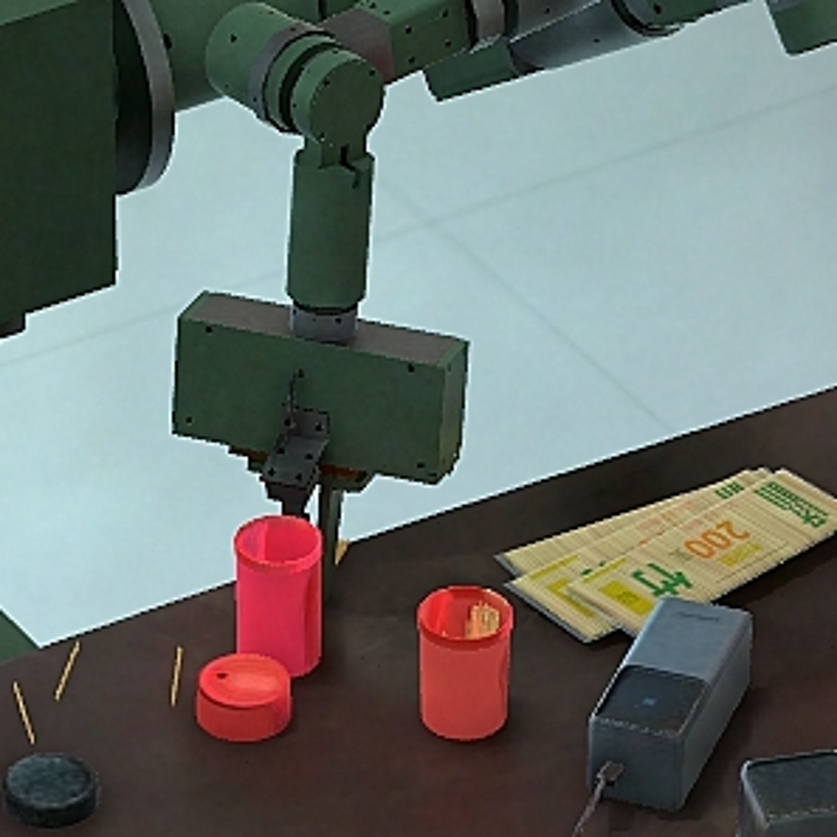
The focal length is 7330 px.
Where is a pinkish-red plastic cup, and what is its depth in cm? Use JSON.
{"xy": [266, 607], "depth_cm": 397.3}
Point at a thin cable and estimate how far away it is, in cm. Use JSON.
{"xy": [615, 776], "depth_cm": 386.9}
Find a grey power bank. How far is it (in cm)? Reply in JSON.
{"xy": [660, 683], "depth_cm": 389.9}
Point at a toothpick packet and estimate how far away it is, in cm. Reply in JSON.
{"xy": [683, 556], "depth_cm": 405.4}
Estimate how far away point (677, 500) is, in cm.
411.7
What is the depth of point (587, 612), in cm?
402.3
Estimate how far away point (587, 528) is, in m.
4.098
